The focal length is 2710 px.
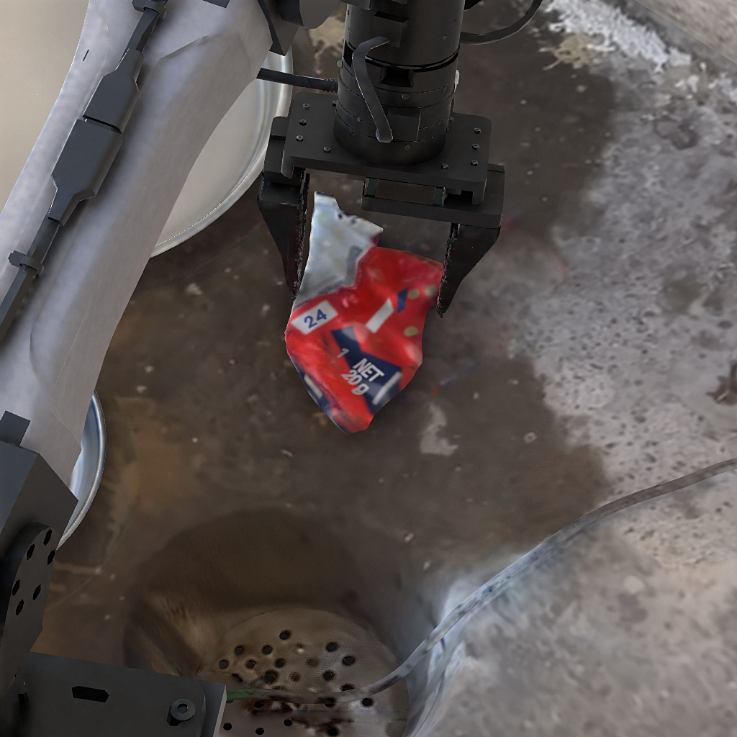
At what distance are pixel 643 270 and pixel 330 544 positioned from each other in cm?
23.2

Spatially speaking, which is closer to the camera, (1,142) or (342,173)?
(342,173)

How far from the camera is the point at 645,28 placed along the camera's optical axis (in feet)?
5.063

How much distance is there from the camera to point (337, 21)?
1556 mm

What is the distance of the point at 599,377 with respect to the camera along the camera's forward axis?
142.8 cm

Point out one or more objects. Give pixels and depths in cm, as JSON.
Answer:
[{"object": "red snack wrapper", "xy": [358, 371], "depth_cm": 140.1}]

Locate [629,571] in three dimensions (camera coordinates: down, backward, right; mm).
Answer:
(102, -1362, 131)

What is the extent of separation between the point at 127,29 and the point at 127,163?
0.053 m

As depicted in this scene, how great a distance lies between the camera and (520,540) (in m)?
1.374

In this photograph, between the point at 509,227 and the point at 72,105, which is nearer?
the point at 72,105

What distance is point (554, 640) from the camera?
4.400 feet

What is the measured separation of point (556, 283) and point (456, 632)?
8.51 inches

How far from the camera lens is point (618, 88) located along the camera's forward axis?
1529mm

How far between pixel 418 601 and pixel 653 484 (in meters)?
0.135

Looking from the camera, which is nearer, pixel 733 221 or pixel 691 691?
pixel 691 691

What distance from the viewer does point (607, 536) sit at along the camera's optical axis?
137.4 centimetres

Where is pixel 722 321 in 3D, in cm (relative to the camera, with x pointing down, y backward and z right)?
(-2.5, -144.5, 18.9)

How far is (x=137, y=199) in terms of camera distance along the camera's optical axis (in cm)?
99.4
